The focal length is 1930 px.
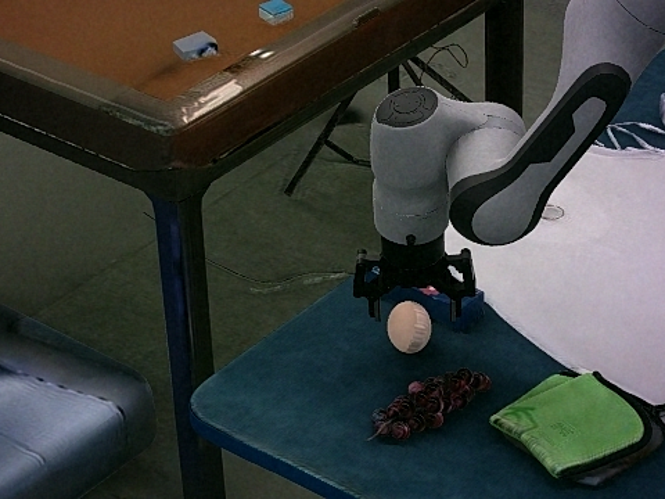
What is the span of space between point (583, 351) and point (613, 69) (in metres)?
0.473

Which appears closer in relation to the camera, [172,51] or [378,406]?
[378,406]

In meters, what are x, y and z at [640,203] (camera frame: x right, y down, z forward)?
(0.424, -0.064, 2.657)

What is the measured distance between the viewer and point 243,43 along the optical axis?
317.6 cm

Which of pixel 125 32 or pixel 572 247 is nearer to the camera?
pixel 572 247

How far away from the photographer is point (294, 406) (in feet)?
7.570

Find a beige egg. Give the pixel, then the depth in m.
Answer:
(416, 327), 2.351 m

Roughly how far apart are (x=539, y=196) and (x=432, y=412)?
314 mm

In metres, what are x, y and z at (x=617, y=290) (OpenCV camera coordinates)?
(0.366, 0.053, 2.483)

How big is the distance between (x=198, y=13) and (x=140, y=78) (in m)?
0.242

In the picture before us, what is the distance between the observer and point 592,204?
2659 mm

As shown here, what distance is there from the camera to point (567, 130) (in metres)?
2.044

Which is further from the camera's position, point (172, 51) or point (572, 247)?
point (172, 51)

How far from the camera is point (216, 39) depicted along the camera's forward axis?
319.2 cm

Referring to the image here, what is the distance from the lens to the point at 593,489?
216.0cm

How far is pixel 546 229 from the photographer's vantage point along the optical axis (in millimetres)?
2610

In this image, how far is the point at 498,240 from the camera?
6.928 ft

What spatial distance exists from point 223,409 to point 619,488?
48.1 cm
